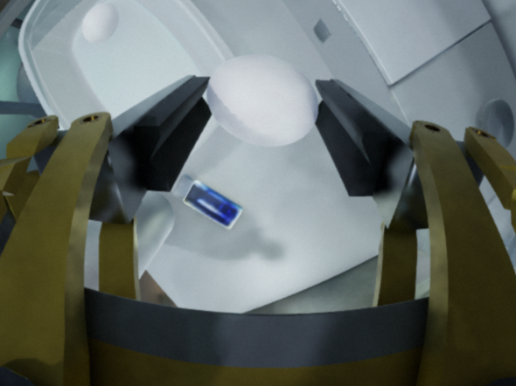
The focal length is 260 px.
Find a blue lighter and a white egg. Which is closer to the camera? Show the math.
Blue lighter: pixel (232, 210), depth ≈ 27.0 cm
White egg: pixel (240, 105), depth ≈ 10.2 cm
Comparison: 10.2 < 27.0
Closer to the camera: white egg
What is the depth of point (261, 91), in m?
0.100
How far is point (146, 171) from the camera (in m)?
0.067
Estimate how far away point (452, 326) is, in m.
0.013
